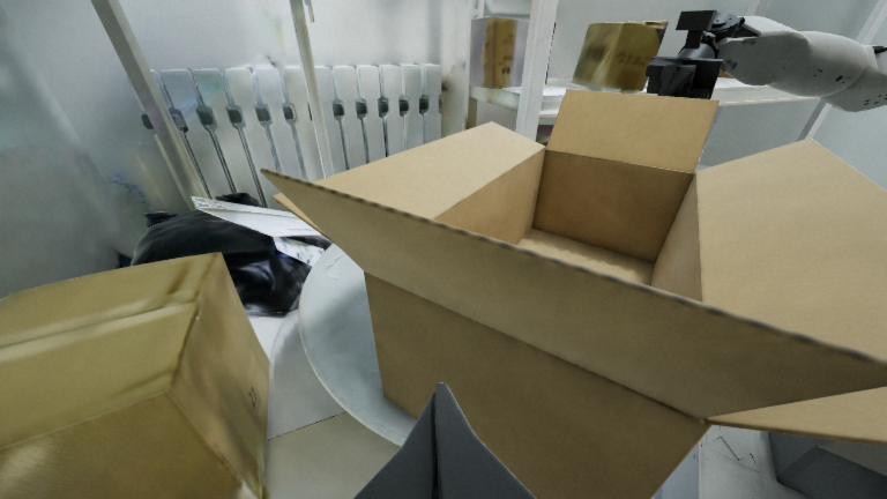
find the forward offset of point column 430, row 228 from the fingertips along the tool axis
a: 7.0 centimetres b: 15.3 centimetres c: 3.2 centimetres d: 1.5 centimetres
c
Which way and how far, horizontally and vertically, to line the fingers up with point column 430, row 228?
a: left 0.4 centimetres, down 4.9 centimetres b: left 0.4 centimetres, up 4.9 centimetres
b
Am I to the right of point column 765, row 231, meaning I should slide left?
a: No b: Yes
a
Advance the TCP 10 centimetres along its approach direction: would it remain short of point column 765, row 231?
a: No b: Yes
b
Is the gripper pointing at point column 444, row 369 tightly enough, meaning within 5 centimetres?
a: No b: Yes
a
Is point column 444, row 369 still farther away than 20 centimetres along the line the tool tip is pointing?
a: Yes b: No
b
Seen from my wrist camera, is point column 765, row 231 above or below my line, and how far?
Up 1.6 centimetres
